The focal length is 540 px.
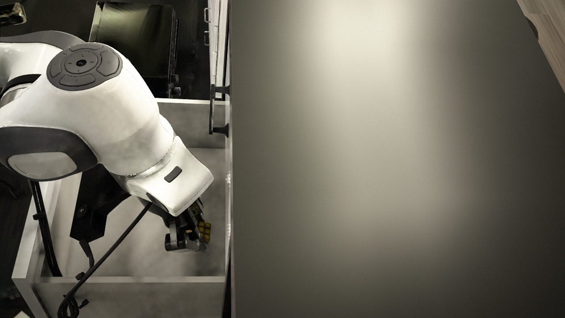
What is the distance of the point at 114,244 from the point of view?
2.012 ft

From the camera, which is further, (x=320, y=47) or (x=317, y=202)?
(x=320, y=47)

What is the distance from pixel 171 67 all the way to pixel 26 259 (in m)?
1.961

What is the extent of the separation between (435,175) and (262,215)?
0.593 feet

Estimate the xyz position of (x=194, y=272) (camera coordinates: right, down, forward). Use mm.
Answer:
(-133, 171, 813)

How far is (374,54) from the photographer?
0.633 meters

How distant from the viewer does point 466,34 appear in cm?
68.0

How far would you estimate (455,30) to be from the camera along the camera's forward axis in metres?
0.682

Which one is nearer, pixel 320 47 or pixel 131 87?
pixel 131 87

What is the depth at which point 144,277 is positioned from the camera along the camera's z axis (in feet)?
2.222

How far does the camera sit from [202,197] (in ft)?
2.935

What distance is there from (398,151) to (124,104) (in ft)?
0.911

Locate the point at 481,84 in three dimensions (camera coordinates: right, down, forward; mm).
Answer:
(231, -86, 626)

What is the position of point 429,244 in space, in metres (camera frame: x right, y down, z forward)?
(0.132, 0.077, 0.485)

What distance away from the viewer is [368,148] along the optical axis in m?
0.544

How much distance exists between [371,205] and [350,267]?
0.070m

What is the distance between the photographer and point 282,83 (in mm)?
584

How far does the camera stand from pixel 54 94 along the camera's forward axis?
51.2 cm

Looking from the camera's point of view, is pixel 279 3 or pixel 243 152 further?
pixel 279 3

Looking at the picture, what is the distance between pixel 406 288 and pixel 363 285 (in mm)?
38

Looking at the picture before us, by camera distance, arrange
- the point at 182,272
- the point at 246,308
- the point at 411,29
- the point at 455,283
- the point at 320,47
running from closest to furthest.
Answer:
the point at 246,308
the point at 455,283
the point at 320,47
the point at 411,29
the point at 182,272

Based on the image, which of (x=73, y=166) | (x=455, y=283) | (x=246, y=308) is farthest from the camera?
(x=73, y=166)

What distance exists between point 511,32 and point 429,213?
0.326 meters
